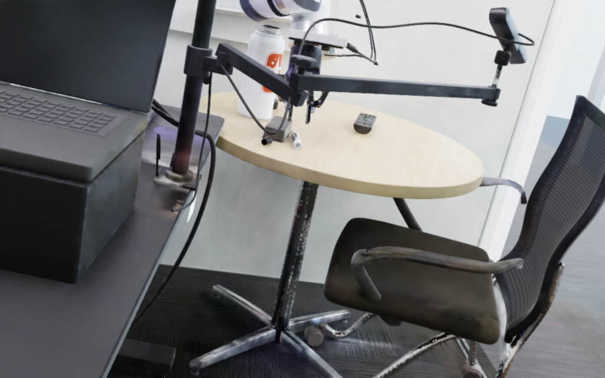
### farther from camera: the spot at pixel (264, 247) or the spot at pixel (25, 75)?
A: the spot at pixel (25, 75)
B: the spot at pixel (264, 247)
B: the spot at pixel (264, 247)

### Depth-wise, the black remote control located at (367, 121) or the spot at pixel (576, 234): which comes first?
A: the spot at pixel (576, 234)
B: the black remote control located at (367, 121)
A: the spot at pixel (576, 234)

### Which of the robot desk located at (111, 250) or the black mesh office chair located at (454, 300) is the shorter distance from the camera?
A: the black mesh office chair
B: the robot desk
B: the robot desk

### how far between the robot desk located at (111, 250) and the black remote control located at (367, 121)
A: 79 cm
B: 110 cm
B: 110 cm

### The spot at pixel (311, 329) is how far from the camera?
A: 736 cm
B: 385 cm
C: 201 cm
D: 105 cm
C: 201 cm

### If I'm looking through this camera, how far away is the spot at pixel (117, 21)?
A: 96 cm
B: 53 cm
A: 96 cm

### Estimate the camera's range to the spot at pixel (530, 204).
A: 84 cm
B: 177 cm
B: 177 cm

